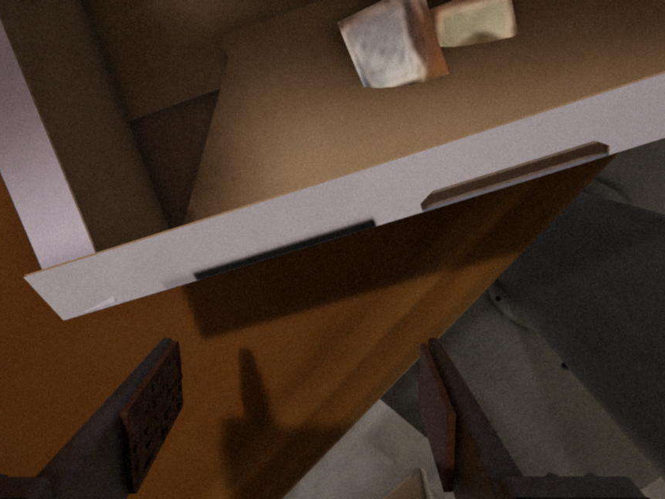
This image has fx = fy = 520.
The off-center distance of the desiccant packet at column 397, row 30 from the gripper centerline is 3.8 cm right.
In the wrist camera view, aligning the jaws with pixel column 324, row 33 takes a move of 0.8 cm right and 12.5 cm up.
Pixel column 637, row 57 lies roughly 19.1 cm from the fingertips.
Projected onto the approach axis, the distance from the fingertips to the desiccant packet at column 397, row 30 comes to 6.0 cm.
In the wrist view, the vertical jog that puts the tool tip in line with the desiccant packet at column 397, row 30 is 12.5 cm up.
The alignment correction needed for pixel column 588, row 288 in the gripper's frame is 19.5 cm right and 2.9 cm down.
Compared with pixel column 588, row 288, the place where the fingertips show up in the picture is lower.
